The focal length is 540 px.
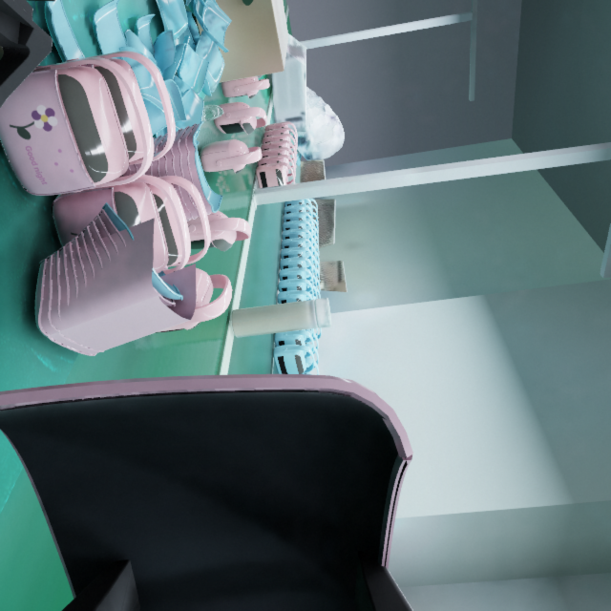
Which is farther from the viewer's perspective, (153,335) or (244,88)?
(244,88)

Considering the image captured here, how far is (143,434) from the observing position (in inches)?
3.91

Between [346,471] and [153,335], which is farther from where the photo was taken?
[153,335]

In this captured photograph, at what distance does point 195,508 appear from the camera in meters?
0.11

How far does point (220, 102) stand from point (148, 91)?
2.321 feet

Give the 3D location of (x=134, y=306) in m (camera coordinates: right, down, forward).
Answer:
(-0.149, 0.001, 0.468)

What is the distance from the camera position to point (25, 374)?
0.47 m

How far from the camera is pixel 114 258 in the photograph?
0.46 meters

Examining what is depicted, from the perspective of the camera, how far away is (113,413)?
0.304 feet

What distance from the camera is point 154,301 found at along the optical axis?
1.536ft

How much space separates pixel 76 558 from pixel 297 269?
6.297 feet

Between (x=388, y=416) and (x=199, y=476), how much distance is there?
0.149 feet

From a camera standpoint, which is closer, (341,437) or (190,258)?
(341,437)

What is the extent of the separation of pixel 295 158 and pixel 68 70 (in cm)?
158.6

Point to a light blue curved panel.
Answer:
[106,15]

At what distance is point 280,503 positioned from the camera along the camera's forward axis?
11.5cm

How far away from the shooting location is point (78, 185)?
0.48 metres

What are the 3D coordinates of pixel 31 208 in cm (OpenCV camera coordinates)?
(-25.8, -9.1, 50.7)
